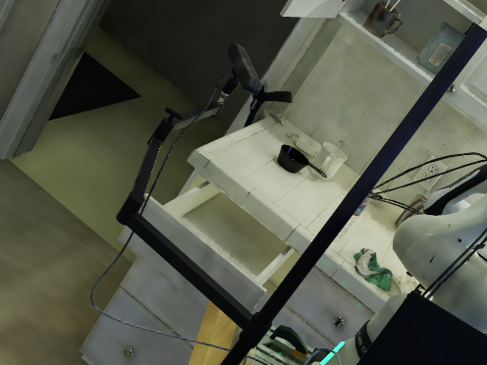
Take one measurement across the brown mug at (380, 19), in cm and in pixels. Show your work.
Physical size ~ 10.1 cm
Edges: (370, 12), (397, 30)
Apparent size = sqrt((397 - 370)**2 + (30 - 12)**2) = 32 px
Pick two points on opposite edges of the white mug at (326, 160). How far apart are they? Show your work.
Physical size ~ 12.4 cm
Edges: (315, 175), (338, 147)
Apparent size = sqrt((338 - 315)**2 + (175 - 147)**2) = 36 px
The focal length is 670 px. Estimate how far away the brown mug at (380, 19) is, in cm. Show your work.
Depth = focal length * physical size / apparent size = 670 * 10.1 / 32 = 211.5 cm
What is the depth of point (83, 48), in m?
2.758
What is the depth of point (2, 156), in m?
2.781
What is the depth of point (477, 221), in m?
1.206
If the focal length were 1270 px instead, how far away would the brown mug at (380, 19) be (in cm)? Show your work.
Depth = focal length * physical size / apparent size = 1270 * 10.1 / 32 = 400.8 cm
